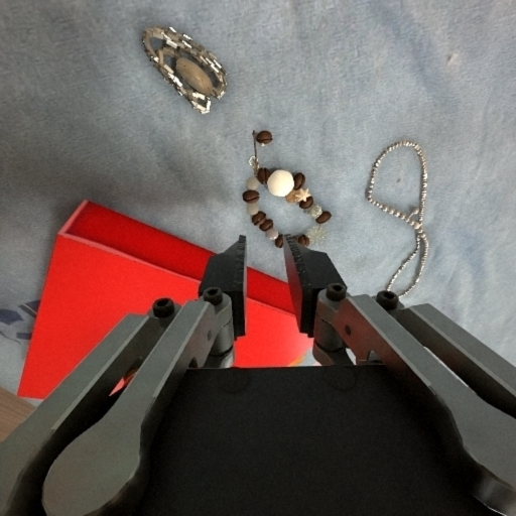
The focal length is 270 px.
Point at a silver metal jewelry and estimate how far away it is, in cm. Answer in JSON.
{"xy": [192, 80], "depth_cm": 13.7}
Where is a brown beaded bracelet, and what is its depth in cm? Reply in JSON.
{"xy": [279, 179], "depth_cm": 17.1}
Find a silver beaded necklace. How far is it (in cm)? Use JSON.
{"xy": [411, 222], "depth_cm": 21.7}
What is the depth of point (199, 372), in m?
0.053
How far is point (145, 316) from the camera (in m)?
0.059
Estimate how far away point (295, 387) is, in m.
0.050
